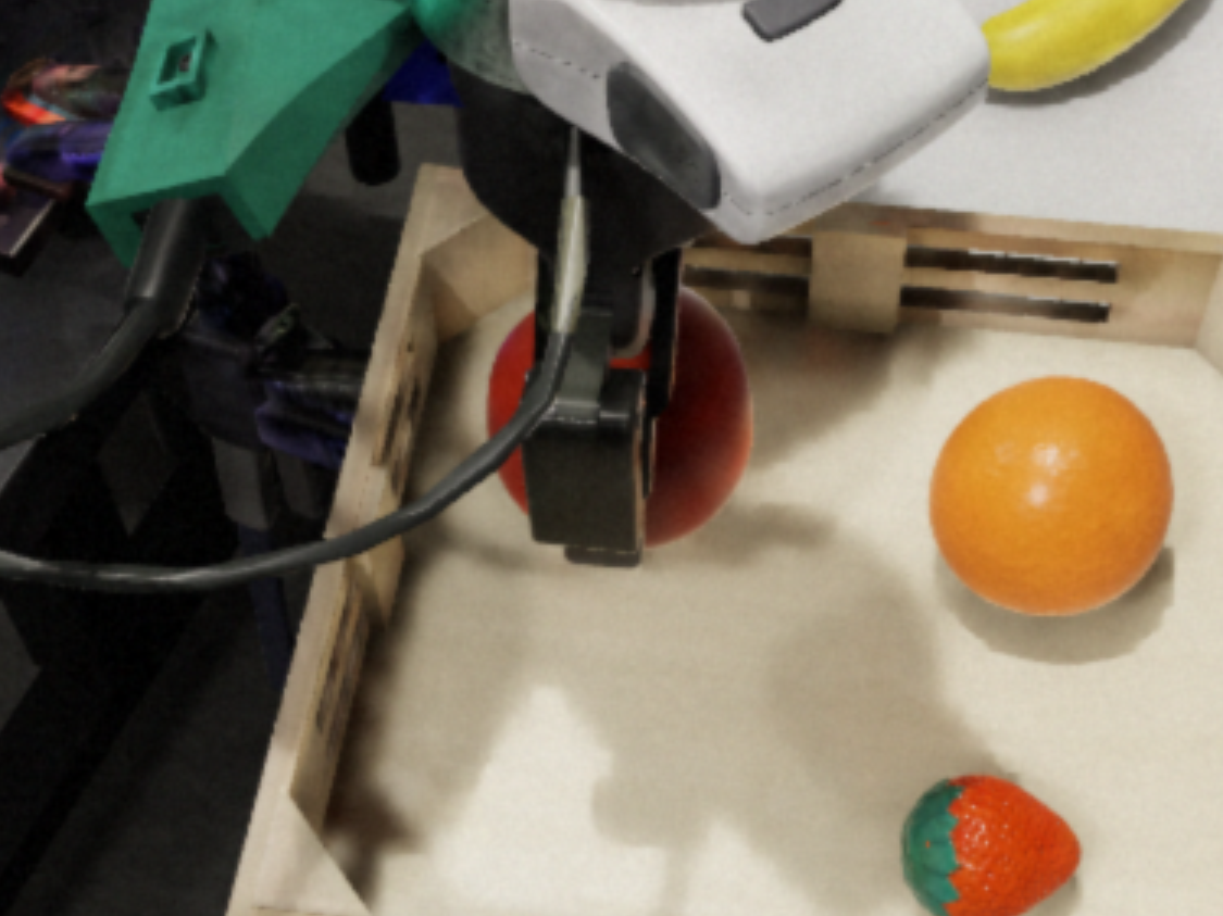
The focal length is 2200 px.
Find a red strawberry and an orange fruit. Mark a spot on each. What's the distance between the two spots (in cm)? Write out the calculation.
Red strawberry: pixel (963, 855), depth ≈ 60.2 cm
Orange fruit: pixel (1025, 516), depth ≈ 63.4 cm
Difference in the image plane ≈ 9.7 cm
Depth difference = 63.4 - 60.2 = 3.2 cm
Total distance = √(difference in the image plane² + depth difference²) = √(9.7² + 3.2²) = 10.2 cm
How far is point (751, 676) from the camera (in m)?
0.678
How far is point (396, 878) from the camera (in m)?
0.646
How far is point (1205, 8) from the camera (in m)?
0.835
